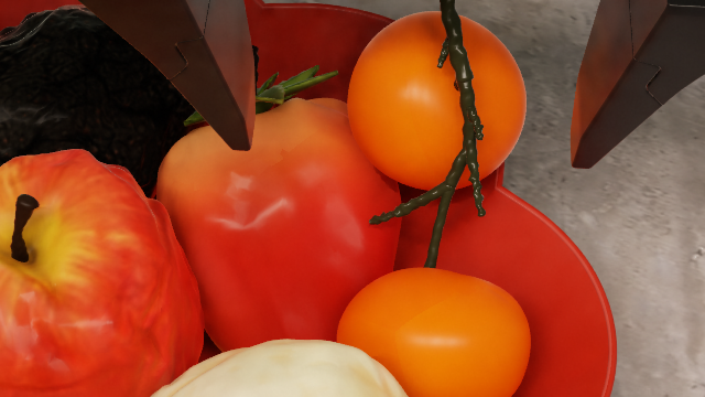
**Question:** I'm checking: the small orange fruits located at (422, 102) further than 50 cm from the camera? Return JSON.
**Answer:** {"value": false}

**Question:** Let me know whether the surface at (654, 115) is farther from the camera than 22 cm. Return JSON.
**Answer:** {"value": true}

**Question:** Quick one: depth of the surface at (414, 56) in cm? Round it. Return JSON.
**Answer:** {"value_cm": 38}

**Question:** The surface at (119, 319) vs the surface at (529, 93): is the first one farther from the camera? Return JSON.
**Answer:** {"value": false}

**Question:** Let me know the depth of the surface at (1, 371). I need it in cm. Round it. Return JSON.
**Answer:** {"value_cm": 34}

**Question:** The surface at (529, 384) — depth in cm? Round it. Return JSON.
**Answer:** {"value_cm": 38}

